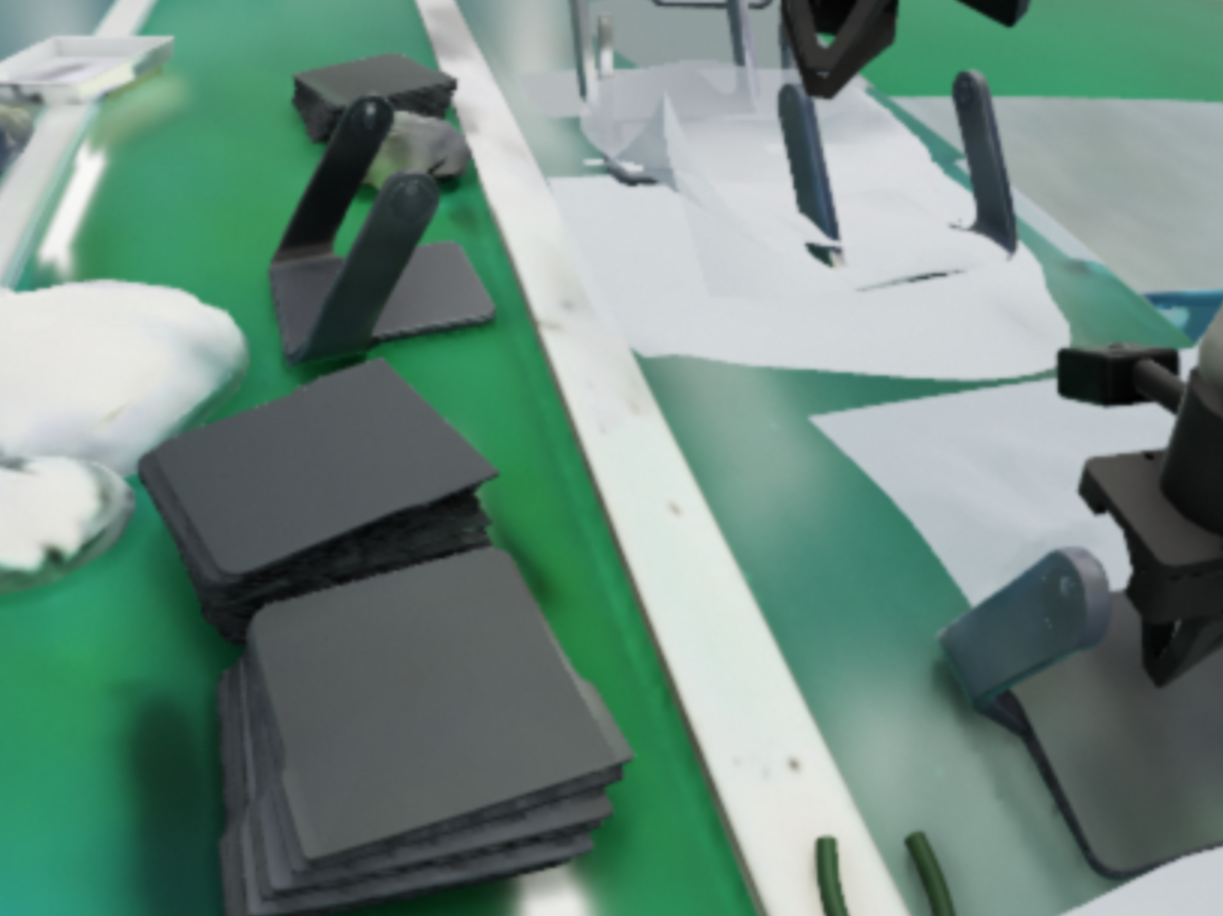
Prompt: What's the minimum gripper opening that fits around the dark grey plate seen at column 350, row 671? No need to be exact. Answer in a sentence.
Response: From the image, the width of the dark grey plate seen at column 350, row 671 is estimated at 0.13 m.

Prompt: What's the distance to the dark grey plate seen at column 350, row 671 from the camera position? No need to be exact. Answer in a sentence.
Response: The dark grey plate seen at column 350, row 671 lies at roughly 0.47 m from the camera.

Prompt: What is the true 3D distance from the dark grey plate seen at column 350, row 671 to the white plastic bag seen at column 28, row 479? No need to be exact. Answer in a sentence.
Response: The straight-line distance between the dark grey plate seen at column 350, row 671 and the white plastic bag seen at column 28, row 479 is 0.24 m.

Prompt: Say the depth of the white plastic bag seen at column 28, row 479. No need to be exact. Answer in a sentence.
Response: From the viewpoint of this photo, the white plastic bag seen at column 28, row 479 is 0.56 m away.

